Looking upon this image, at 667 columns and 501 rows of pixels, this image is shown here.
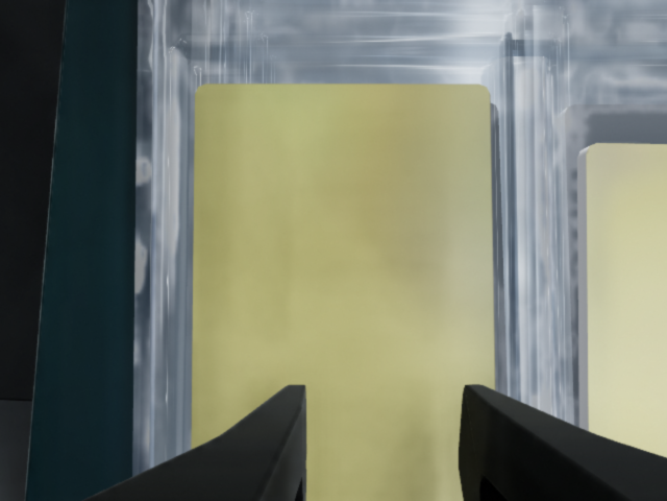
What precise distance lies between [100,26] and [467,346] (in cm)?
12.8

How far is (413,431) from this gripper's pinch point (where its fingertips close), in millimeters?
21

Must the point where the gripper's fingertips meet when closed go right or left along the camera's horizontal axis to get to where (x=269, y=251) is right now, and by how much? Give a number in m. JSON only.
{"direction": "left", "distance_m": 0.019}

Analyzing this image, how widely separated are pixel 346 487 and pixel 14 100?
2.162ft

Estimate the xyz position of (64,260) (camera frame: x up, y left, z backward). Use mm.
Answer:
(-3, 69, -185)

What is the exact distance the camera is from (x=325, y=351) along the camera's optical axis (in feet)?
0.425

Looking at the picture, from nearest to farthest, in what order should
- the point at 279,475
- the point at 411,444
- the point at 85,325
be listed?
the point at 279,475, the point at 411,444, the point at 85,325

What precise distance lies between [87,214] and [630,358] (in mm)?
132

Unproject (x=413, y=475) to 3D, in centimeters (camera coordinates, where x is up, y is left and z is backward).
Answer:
(-3.9, -1.4, -12.8)

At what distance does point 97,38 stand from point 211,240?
89 millimetres

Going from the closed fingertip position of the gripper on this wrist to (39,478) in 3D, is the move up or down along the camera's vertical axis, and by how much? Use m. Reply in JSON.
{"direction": "down", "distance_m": 0.031}

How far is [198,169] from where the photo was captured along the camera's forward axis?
0.131 metres

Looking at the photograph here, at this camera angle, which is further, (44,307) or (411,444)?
(44,307)

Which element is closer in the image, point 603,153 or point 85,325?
point 603,153

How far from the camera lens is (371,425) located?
0.129 m

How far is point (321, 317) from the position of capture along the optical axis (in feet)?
0.426

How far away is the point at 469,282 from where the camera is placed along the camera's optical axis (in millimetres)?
131

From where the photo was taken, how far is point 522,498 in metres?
0.078

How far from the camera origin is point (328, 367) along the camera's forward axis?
0.424ft

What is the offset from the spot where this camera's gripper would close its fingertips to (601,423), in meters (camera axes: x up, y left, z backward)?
(-0.004, -0.040, -0.019)

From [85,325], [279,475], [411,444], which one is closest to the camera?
[279,475]

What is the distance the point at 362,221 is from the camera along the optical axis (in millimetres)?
131

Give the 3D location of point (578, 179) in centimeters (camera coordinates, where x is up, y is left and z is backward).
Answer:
(1.3, -4.6, -13.6)

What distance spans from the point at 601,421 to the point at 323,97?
0.250ft

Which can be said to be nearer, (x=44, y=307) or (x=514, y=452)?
(x=514, y=452)

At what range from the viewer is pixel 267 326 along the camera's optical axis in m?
0.130
